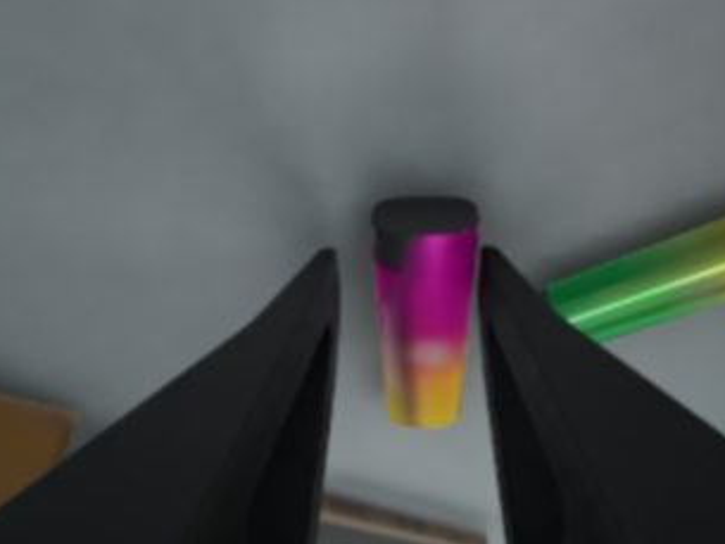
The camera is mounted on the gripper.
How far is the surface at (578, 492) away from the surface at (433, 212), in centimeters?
6.0 centimeters
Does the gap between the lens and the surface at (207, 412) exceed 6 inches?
no
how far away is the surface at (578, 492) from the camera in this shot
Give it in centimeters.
5.8 centimeters
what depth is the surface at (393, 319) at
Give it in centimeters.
12.7 centimeters
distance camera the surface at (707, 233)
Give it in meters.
0.109 meters
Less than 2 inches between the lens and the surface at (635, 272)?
no
